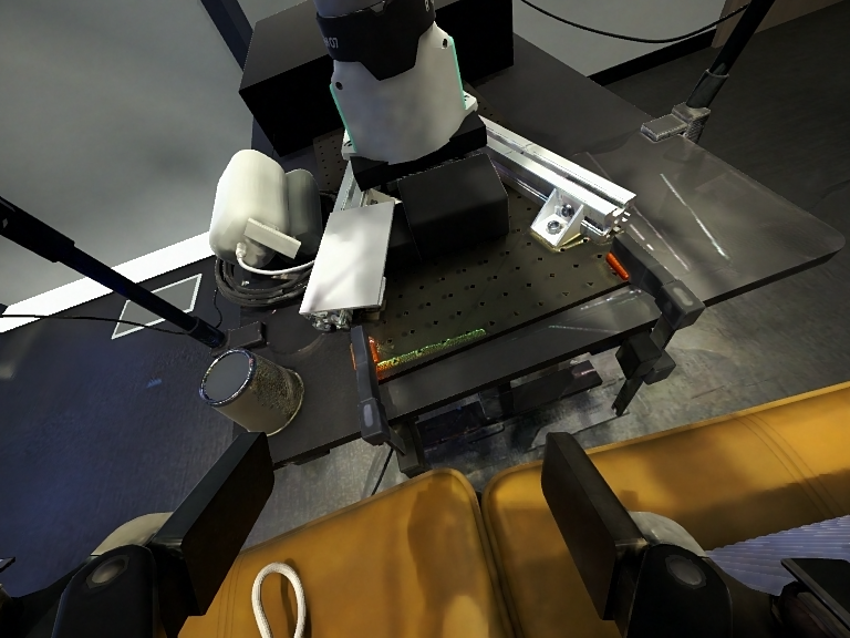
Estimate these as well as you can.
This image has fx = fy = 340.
my fingertips and the grey cup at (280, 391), less than 500mm apart?
Answer: yes
Compute the x-y correction (end-effector frame, no approach) needed to point the gripper at the point at (375, 178). (in mm) Use a full sentence.
Answer: To center the point at (375, 178) on the tool axis, the gripper moves 57mm to the left and 112mm up.
In the wrist view, how should the gripper be shifted to sit in line with the point at (204, 631)? (in mm) Use a full sentence.
Answer: Centering the claw on the point at (204, 631) means moving it 175mm to the left and 254mm down.
how much do i slide the jaws over and up or down so they're lined up on the tangled white cord
(in mm) Use a full sentence.
Answer: The horizontal and vertical correction to target the tangled white cord is 99mm to the left and 211mm down.
how far left right up down to get on the point at (454, 261)
(in mm) Use a full sentence.
Answer: Relative to where the gripper currently aims, the point at (454, 261) lies 38mm to the right and 18mm up.
Along the direction of approach, how far does the point at (204, 631) lie ahead of the tips? (in mm) Use a full sentence.
Answer: Only counting the approach direction, the point at (204, 631) is forward of the fingertip plane by 87mm.
